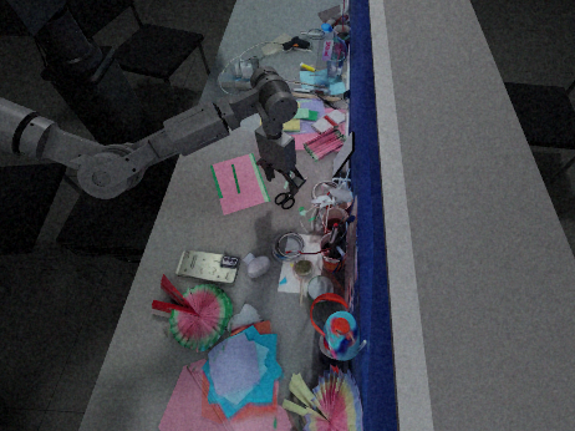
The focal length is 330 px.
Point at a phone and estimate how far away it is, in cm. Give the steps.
Location: (212, 272)
Edge pixels: (179, 262), (237, 270)
Apparent size = √((237 − 179)² + (270 − 262)²) = 59 px
Real size ≈ 16.3 cm
Depth = focal length × real size / apparent size = 330 × 16.3 / 59 = 91.2 cm
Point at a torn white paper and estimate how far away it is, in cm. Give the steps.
Location: (250, 313)
Edge pixels: (228, 325), (256, 311)
Apparent size = √((256 − 228)² + (325 − 311)²) = 31 px
Real size ≈ 7.5 cm
Depth = focal length × real size / apparent size = 330 × 7.5 / 31 = 79.8 cm
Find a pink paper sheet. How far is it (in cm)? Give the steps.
Location: (250, 175)
Edge pixels: (216, 190), (261, 176)
Apparent size = √((261 − 216)² + (190 − 176)²) = 47 px
Real size ≈ 14.8 cm
Depth = focal length × real size / apparent size = 330 × 14.8 / 47 = 103.9 cm
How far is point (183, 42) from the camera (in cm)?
197.0
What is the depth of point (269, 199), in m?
1.013
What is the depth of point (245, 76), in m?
1.295
